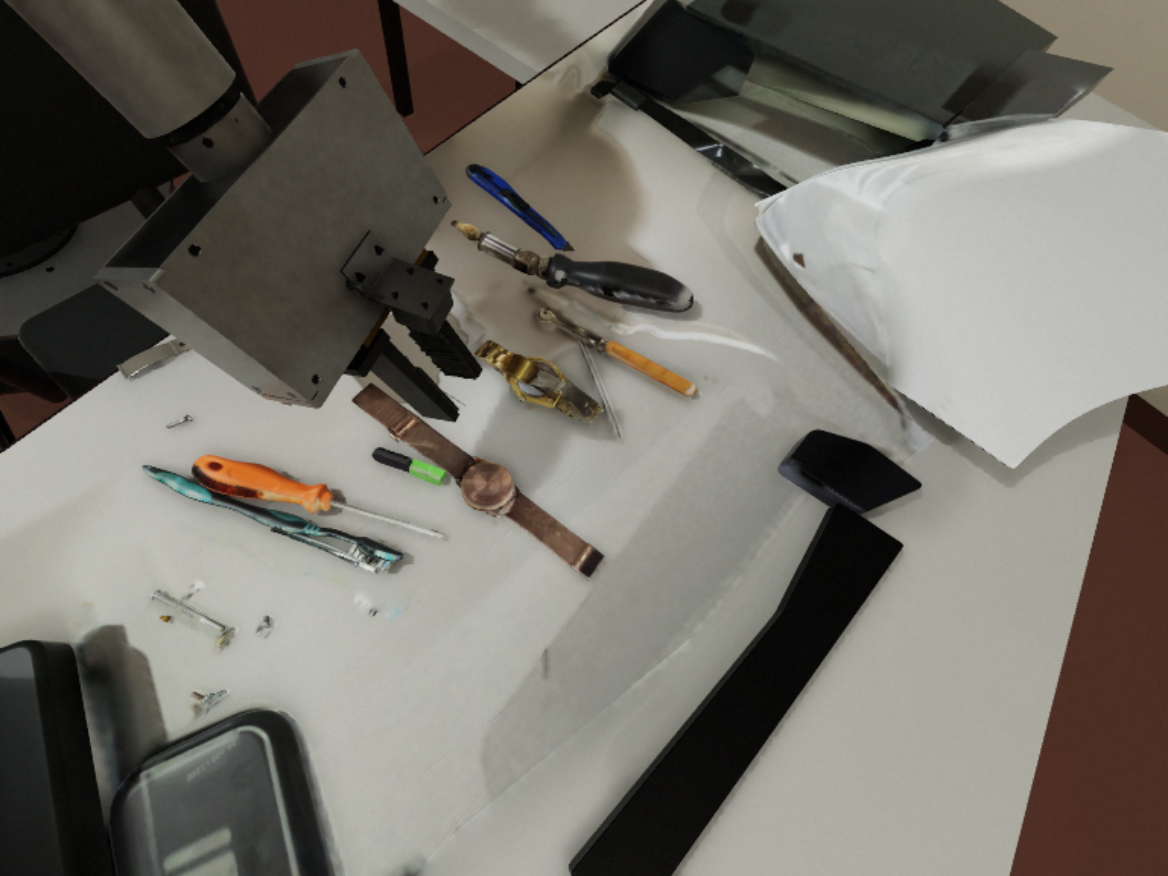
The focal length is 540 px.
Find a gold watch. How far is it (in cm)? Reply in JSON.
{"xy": [543, 380], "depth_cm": 43.5}
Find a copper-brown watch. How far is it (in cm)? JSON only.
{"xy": [490, 478], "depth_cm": 40.0}
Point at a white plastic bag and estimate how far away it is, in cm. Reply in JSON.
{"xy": [966, 260], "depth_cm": 40.9}
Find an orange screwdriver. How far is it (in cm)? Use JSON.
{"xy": [238, 478], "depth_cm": 35.9}
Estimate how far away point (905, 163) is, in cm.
44.7
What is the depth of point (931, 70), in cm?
57.1
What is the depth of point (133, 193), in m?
0.75
